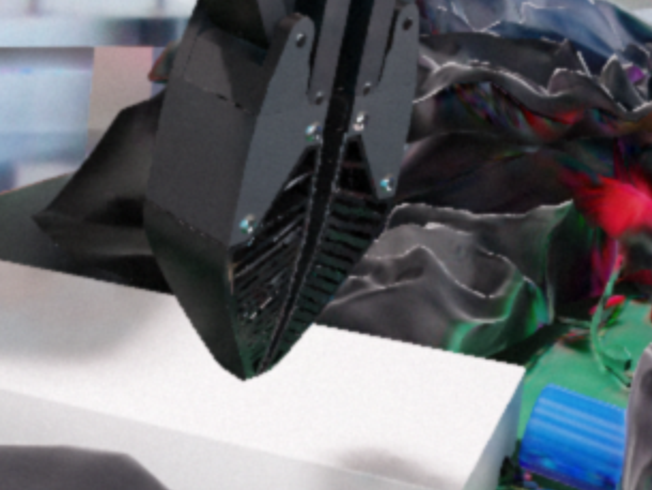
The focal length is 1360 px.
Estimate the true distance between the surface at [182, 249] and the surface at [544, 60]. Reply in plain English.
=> I'd say 0.554m.
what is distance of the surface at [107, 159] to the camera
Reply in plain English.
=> Roughly 0.843m from the viewpoint.
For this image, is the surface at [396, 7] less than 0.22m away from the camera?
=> no
